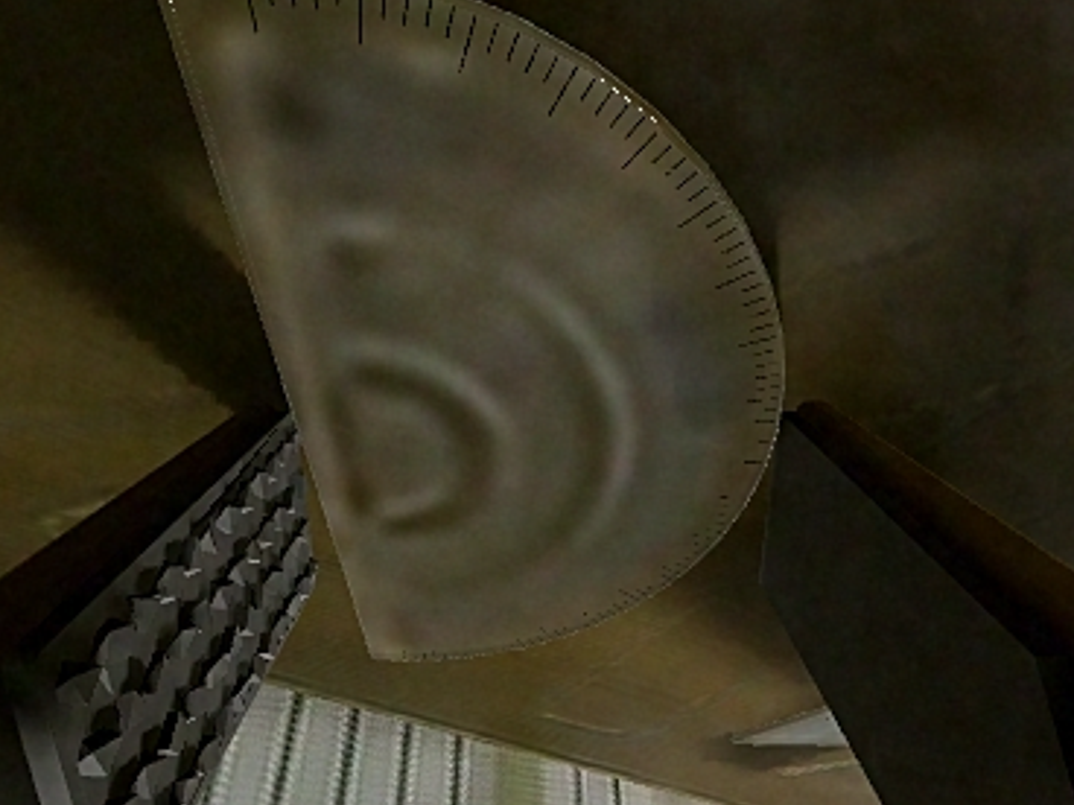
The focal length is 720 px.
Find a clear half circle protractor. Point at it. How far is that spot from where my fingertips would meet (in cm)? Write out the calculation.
Where the fingertips would meet: at (537, 499), depth ~ 9.3 cm
Clear half circle protractor: at (491, 240), depth ~ 7.1 cm
Forward = object depth - fingertip depth = 7.1 - 9.3 = -2.2 cm
Right of the fingertips ~ -0.5 cm
Down from the fingertips ~ -2.7 cm
Distance = sqrt(forward**2 + right**2 + down**2) = sqrt((-2.2)**2 + (-0.5)**2 + (-2.7)**2) = 3.5 cm
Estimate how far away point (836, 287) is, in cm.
9.4
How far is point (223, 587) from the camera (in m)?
0.066
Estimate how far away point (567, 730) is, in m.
0.196
